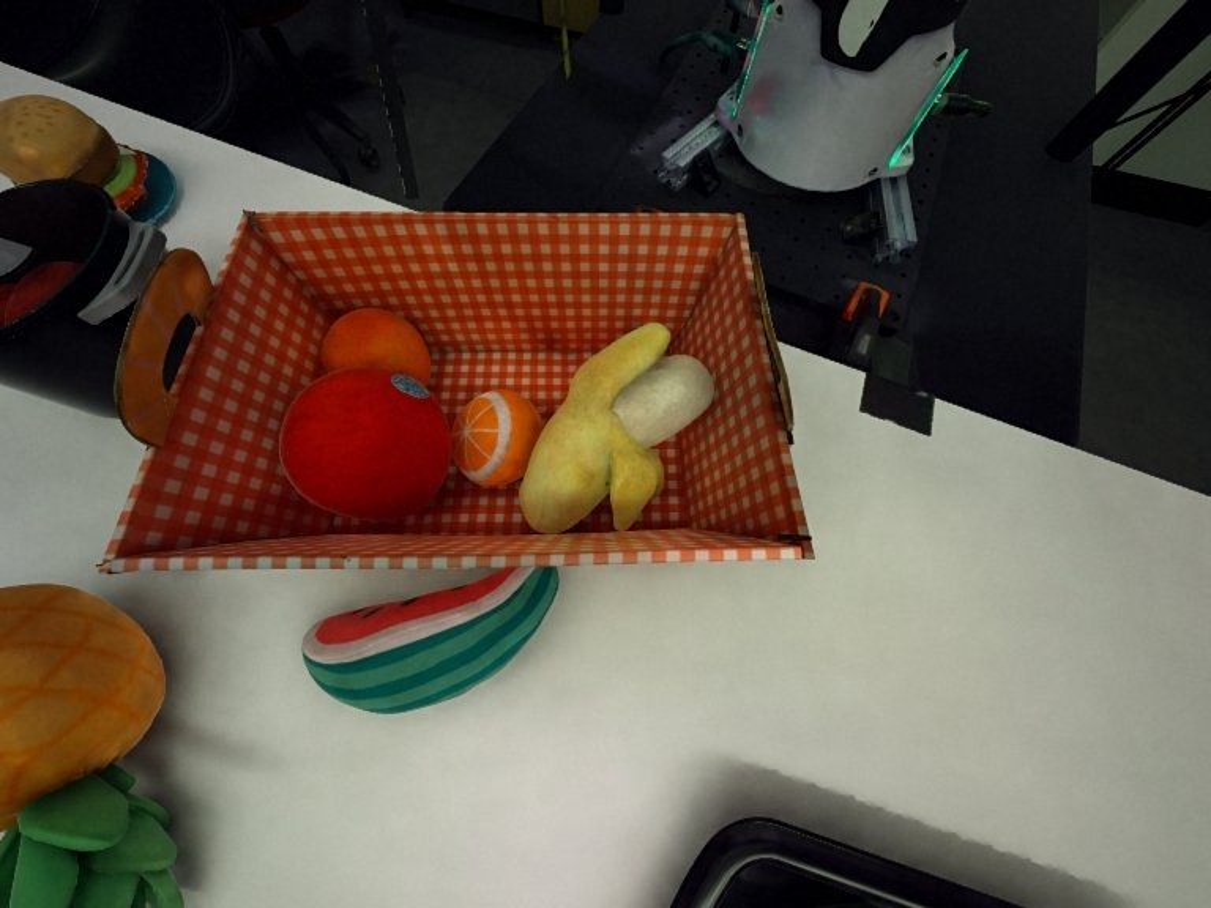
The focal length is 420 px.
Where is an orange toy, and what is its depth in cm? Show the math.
Pixel: (491, 439)
Opposite edges: (476, 482), (512, 392)
Span in the image = sqrt((512 - 476)**2 + (482 - 392)**2) = 97 px
True span ~ 5.4 cm
Distance from the camera = focal length * true span / span in the image = 420 * 5.4 / 97 = 23.4 cm
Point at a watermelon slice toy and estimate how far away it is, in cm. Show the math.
Pixel: (488, 621)
Opposite edges: (313, 679), (545, 615)
Span in the image = sqrt((545 - 313)**2 + (679 - 615)**2) = 241 px
True span ~ 11.0 cm
Distance from the camera = focal length * true span / span in the image = 420 * 11.0 / 241 = 19.2 cm
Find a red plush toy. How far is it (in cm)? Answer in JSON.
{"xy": [382, 437], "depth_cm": 18.9}
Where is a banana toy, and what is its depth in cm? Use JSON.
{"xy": [622, 380], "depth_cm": 20.0}
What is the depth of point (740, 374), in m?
0.203
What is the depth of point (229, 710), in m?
0.219
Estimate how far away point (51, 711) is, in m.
0.166
